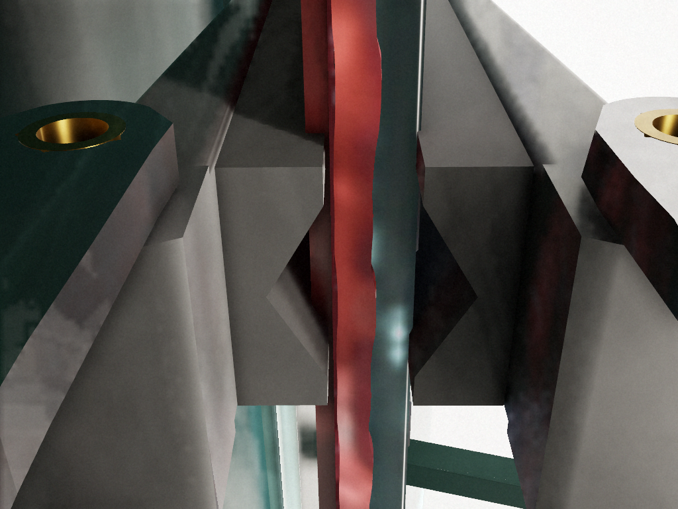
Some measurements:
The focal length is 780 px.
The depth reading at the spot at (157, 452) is 0.050 m.
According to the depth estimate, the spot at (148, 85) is 0.232 m from the camera.
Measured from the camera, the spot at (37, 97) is 0.181 m away.
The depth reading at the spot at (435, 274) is 0.069 m.
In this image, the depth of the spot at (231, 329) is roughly 0.061 m.
